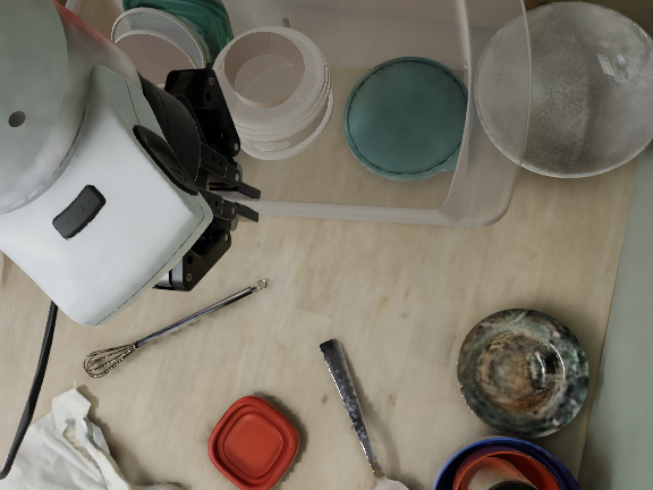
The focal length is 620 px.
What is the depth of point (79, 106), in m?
0.214
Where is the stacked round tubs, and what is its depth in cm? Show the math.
Position in the image: (270, 115)
Opposite edges: (256, 28), (301, 151)
Span in the image = √((301 - 256)² + (151 - 28)²) = 131 px
True span ≈ 10.1 cm
Depth = focal length × true span / span in the image = 620 × 10.1 / 131 = 47.8 cm
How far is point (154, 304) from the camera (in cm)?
54.4
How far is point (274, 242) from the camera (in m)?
0.537
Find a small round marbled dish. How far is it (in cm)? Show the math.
Position in the image: (509, 362)
Opposite edges: (457, 373), (589, 373)
Span in the image = 589 - 457 = 132 px
True span ≈ 9.6 cm
Depth = focal length × true span / span in the image = 620 × 9.6 / 132 = 45.1 cm
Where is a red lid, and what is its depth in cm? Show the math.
Position in the image: (259, 445)
Opposite edges: (227, 478), (279, 409)
Span in the image = √((279 - 227)² + (478 - 409)²) = 86 px
True span ≈ 6.8 cm
Depth = focal length × true span / span in the image = 620 × 6.8 / 86 = 49.0 cm
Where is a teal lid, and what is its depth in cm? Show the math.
Position in the image: (418, 120)
Opposite edges: (405, 56), (405, 181)
Span in the image = 181 - 56 = 125 px
True span ≈ 11.2 cm
Depth = focal length × true span / span in the image = 620 × 11.2 / 125 = 55.6 cm
